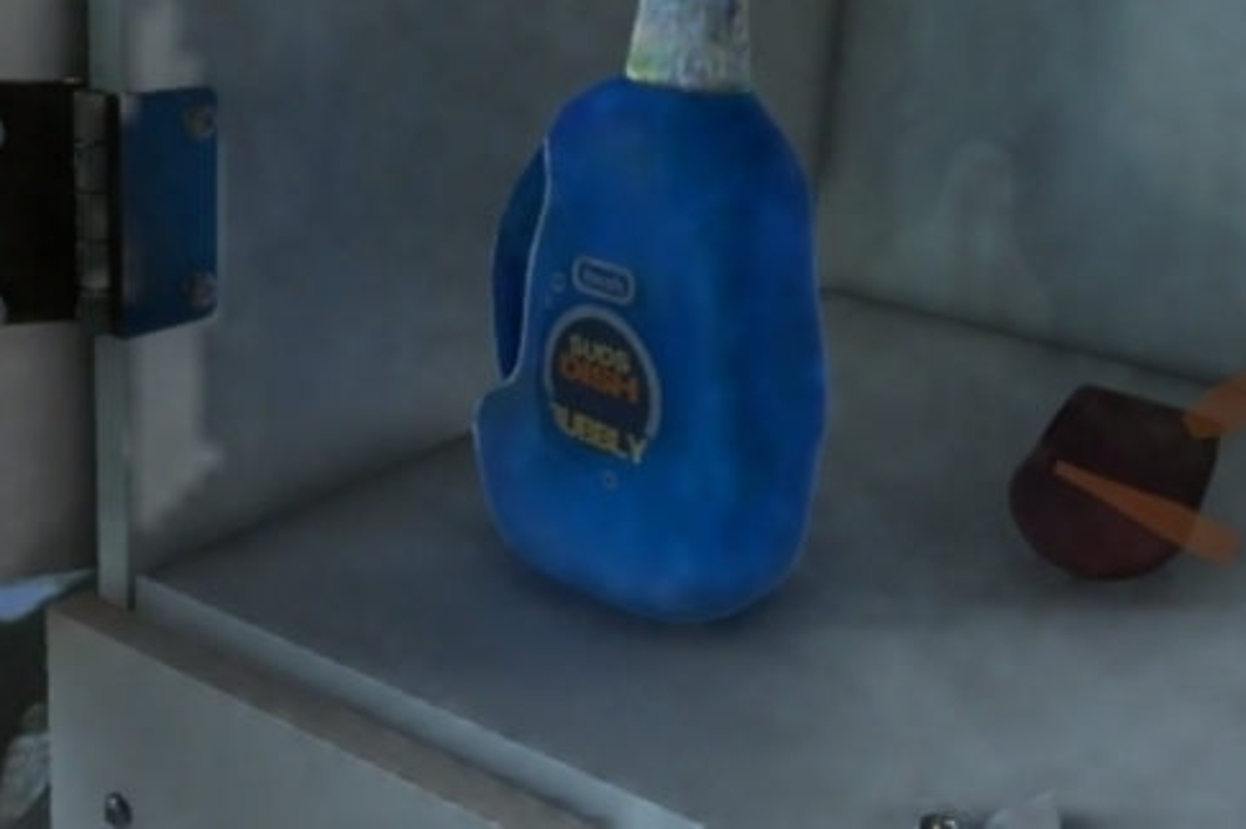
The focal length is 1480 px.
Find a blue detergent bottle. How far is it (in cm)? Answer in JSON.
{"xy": [692, 387], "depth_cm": 27.1}
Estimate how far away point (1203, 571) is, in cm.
33.4
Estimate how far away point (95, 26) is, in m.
0.264
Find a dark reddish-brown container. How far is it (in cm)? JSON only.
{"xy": [1073, 510], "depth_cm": 30.8}
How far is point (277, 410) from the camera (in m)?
0.312
